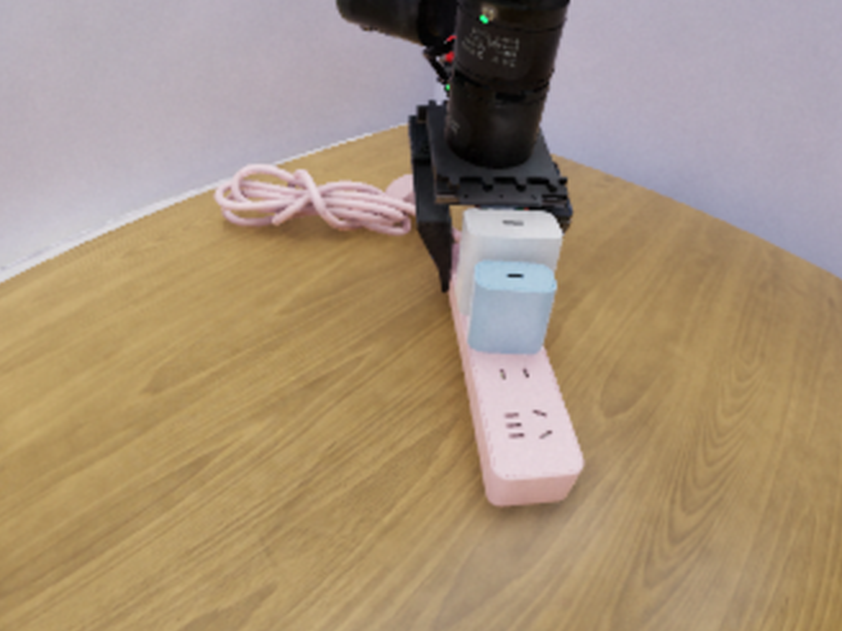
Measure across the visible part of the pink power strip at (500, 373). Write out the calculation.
Real size ≈ 4.7 cm
Opposite edges: (465, 380), (549, 364)
Size in pixels = √((549 − 465)² + (380 − 364)²) = 86 px
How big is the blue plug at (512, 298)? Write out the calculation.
Real size ≈ 5.0 cm
Opposite edges: (505, 353), (517, 261)
Size in pixels = √((517 − 505)² + (353 − 261)²) = 93 px
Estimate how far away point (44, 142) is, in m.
0.388
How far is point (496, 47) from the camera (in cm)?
22.7
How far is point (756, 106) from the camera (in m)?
0.442
